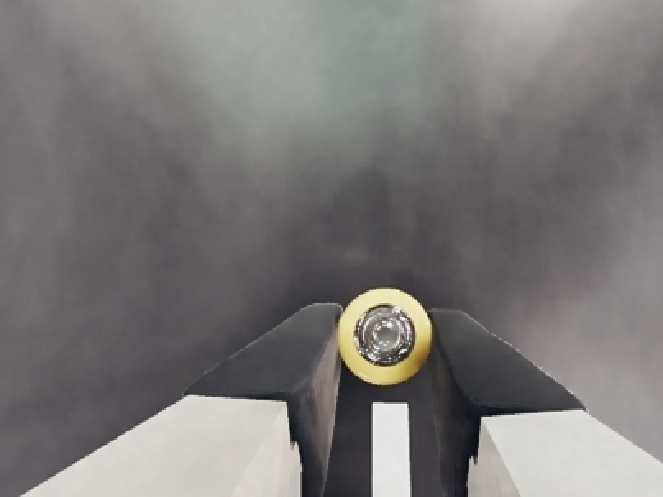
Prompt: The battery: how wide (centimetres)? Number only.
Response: 1.4

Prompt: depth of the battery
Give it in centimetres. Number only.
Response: 5.9

